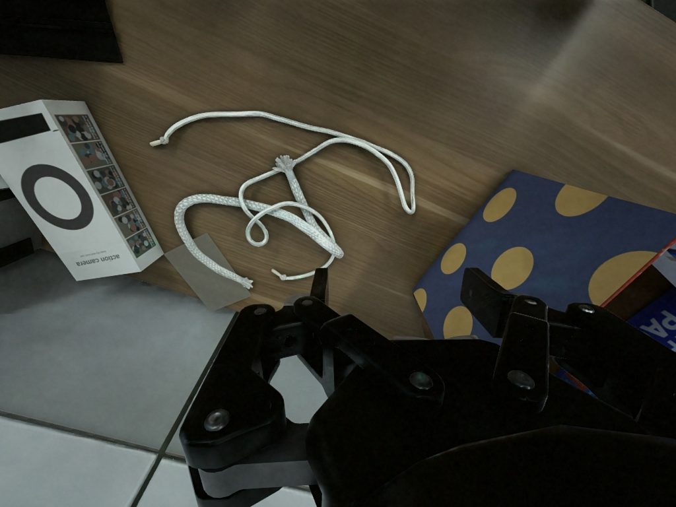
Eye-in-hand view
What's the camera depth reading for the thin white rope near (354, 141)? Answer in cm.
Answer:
36.2 cm
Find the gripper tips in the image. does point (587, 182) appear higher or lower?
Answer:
higher
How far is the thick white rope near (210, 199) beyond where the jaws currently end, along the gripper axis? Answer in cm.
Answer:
25.3 cm
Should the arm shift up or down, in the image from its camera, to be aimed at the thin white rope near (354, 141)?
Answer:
up
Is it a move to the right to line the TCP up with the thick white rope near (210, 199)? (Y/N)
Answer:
N
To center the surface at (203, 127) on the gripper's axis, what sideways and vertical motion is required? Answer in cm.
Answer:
left by 21.5 cm / up by 10.4 cm
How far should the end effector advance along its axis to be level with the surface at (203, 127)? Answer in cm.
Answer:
25.3 cm
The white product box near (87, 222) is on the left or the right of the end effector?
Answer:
left
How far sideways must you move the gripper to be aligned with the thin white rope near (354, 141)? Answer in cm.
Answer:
left by 1.0 cm
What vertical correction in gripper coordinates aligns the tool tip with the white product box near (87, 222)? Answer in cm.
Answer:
down by 1.8 cm
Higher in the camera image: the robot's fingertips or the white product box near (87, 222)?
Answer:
the white product box near (87, 222)
